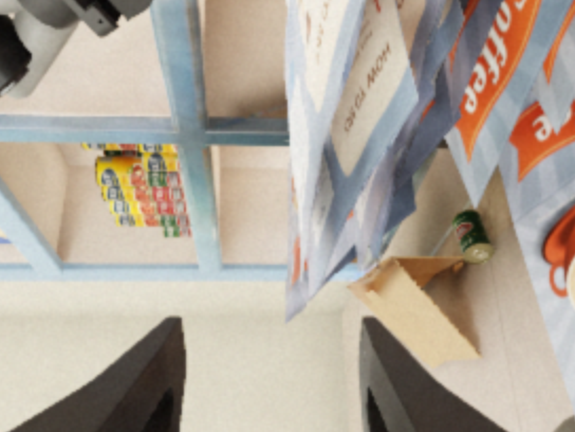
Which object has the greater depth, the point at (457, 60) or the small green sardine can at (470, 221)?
The small green sardine can at (470, 221)
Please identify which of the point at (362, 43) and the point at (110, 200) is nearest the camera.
The point at (362, 43)
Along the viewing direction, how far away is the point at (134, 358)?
10.0 cm
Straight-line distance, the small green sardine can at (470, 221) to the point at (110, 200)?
64.4 cm
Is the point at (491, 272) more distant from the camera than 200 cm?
No
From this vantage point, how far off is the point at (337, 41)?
15.1 cm
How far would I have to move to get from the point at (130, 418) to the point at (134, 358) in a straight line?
1.3 cm
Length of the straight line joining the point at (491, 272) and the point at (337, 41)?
95.7 cm
